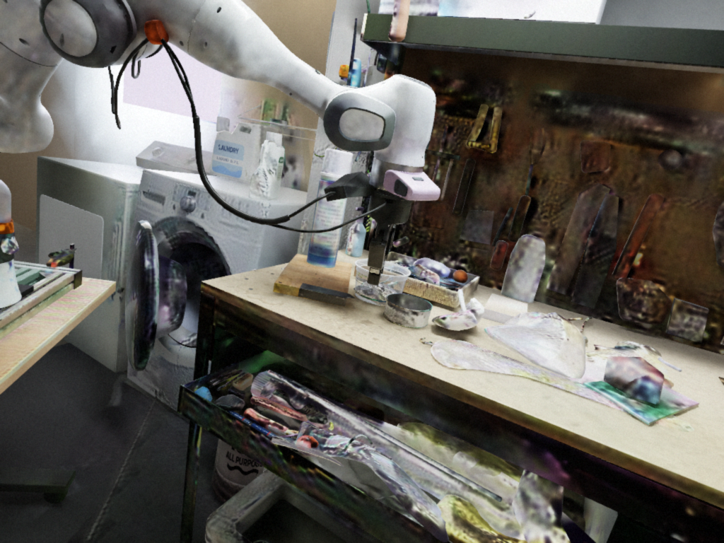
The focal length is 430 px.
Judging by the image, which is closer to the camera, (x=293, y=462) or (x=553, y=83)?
(x=293, y=462)

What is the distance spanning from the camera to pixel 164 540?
127.7 cm

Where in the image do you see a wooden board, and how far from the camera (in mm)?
(289, 282), 824 mm

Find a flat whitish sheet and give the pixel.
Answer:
(440, 351)

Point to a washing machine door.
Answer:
[157, 303]

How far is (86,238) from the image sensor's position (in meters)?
2.007

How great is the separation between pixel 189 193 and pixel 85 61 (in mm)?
1032

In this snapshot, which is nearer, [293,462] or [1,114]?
[293,462]

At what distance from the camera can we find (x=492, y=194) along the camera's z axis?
112.0 centimetres

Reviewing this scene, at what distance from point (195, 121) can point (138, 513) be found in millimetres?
1284

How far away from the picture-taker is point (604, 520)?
0.586m

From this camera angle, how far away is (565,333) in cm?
72.8

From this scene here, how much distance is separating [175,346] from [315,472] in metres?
1.310

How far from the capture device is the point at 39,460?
1466 millimetres

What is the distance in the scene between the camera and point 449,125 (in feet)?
3.753

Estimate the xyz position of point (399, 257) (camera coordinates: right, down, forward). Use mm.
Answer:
(99, -37, 1161)

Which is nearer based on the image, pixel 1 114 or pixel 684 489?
pixel 684 489

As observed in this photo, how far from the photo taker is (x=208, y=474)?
1.549 metres

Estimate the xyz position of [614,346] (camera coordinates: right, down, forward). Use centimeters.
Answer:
(51.2, 15.1, 87.8)

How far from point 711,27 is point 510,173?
47.8 centimetres
